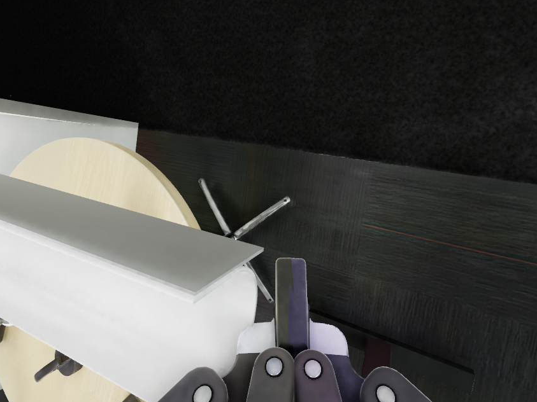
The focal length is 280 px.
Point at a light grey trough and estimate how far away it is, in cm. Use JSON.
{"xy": [177, 289], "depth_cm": 6.2}
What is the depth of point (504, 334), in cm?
90.1
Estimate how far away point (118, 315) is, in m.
0.113
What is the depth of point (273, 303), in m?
1.201
